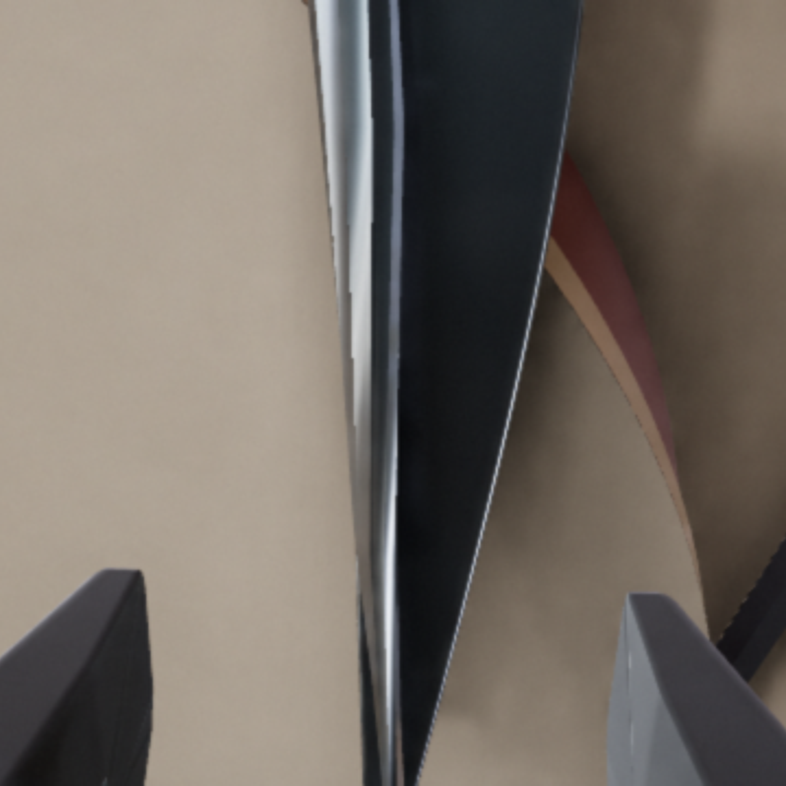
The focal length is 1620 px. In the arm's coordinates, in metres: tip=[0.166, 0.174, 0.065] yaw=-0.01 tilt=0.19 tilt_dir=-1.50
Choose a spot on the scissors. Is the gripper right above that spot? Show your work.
Scissors: pixel (431, 402)
Spot straight below the gripper: (391, 418)
Error right in the picture ≈ 0.003 m
Error up in the picture ≈ -0.001 m
Picture right, in the arm's axes = (cos(yaw), sin(yaw)) = (cos(-0.01), sin(-0.01)) = (1.000, -0.010)
Picture up, in the arm's axes = (-sin(yaw), cos(yaw)) = (0.010, 1.000)
Move = error right × picture right + error up × picture up = 0.003 × (1.000, -0.010) + (-0.001) × (0.010, 1.000) = (0.003, -0.001) m
New position = tip + move = (0.166, 0.174) + (0.003, -0.001) = (0.169, 0.173) m
Distance to move = √(0.003² + (-0.001)²) = 0.003 m
Lined up (within 0.02 m)? 0.003 < 0.02, so yes
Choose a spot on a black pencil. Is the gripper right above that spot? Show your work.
Black pencil: pixel (776, 603)
Spot straight below the gripper: (391, 418)
Error right in the picture ≈ 0.049 m
Error up in the picture ≈ -0.065 m
Picture right, in the arm's axes = (cos(yaw), sin(yaw)) = (cos(-0.01), sin(-0.01)) = (1.000, -0.010)
Picture up, in the arm's axes = (-sin(yaw), cos(yaw)) = (0.010, 1.000)
Move = error right × picture right + error up × picture up = 0.049 × (1.000, -0.010) + (-0.065) × (0.010, 1.000) = (0.048, -0.065) m
New position = tip + move = (0.166, 0.174) + (0.048, -0.065) = (0.214, 0.109) m
Distance to move = √(0.048² + (-0.065)²) = 0.081 m
Lined up (within 0.02 m)? 0.081 ≥ 0.02, so no
